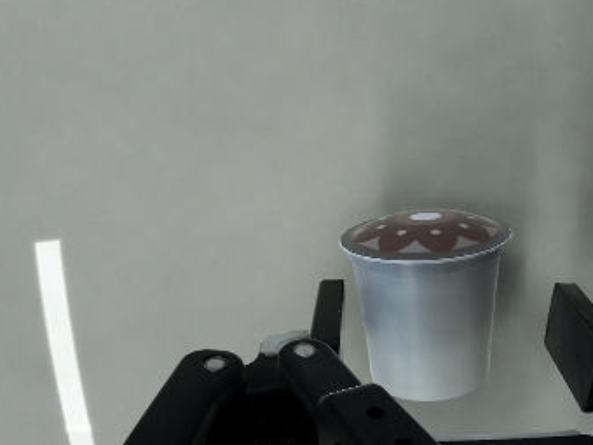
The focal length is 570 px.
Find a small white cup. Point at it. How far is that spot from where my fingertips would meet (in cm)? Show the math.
Where the fingertips would meet: at (445, 302), depth ≈ 17.0 cm
Small white cup: at (433, 341), depth ≈ 15.0 cm
Forward = object depth - fingertip depth = 15.0 - 17.0 = -2.0 cm
Right of the fingertips ≈ -0.6 cm
Down from the fingertips ≈ 0.9 cm
Distance = √(forward² + right² + down²) = √((-2.0)² + (-0.6)² + 0.9²) = 2.3 cm
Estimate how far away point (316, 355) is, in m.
0.12
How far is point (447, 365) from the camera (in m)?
0.15
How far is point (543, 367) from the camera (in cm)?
19.7
